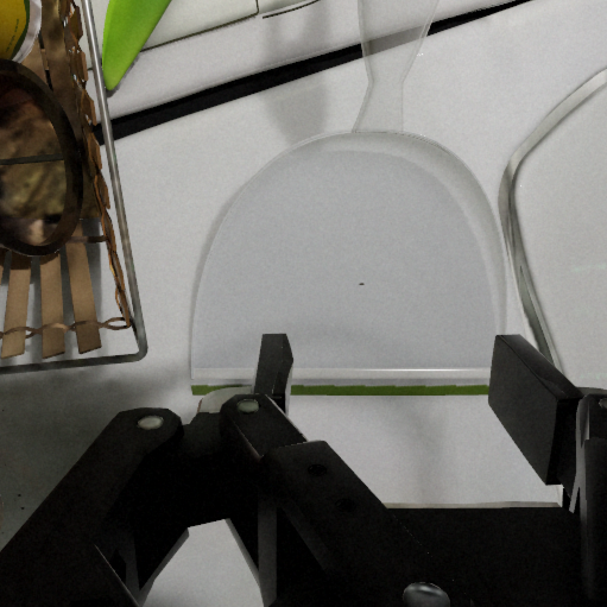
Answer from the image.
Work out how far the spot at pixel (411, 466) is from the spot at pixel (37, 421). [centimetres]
25.7 cm

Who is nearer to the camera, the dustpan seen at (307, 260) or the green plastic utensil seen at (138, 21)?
The green plastic utensil

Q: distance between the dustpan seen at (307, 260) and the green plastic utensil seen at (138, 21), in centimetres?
16.0 cm

